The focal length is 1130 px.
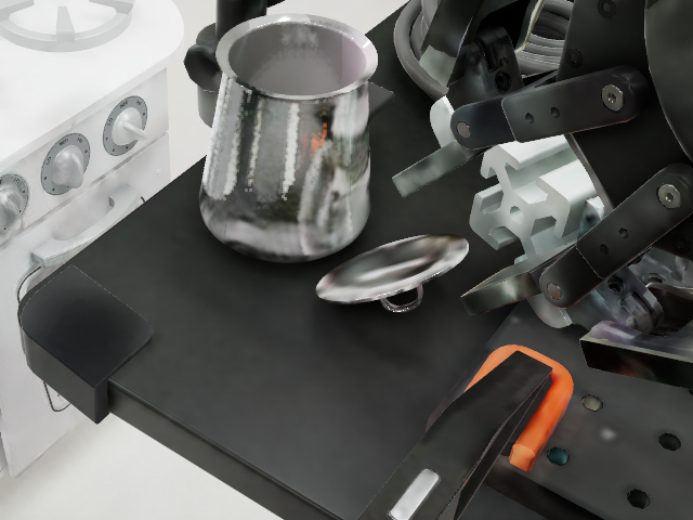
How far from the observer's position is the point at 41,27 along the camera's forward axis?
1.057m

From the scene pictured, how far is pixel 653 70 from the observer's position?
221 millimetres

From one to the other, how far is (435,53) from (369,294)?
91 millimetres

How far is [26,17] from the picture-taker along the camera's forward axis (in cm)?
106.8

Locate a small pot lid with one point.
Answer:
[404,265]

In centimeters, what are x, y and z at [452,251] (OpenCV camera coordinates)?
(3.5, -0.3, 37.3)

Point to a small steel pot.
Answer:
(263, 135)

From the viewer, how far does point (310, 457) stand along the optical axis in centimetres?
34.0

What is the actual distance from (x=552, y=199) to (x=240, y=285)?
110 millimetres

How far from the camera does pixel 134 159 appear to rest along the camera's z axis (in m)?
1.072

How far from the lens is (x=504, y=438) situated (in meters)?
0.323

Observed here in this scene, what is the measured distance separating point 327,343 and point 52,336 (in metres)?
0.089

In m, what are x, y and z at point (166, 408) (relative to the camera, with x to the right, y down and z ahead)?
(-0.056, 0.046, 0.349)

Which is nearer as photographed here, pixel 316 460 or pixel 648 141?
pixel 648 141

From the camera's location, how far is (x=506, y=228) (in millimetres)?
398

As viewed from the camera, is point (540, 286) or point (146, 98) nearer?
point (540, 286)

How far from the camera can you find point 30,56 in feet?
3.348

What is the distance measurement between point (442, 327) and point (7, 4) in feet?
2.550
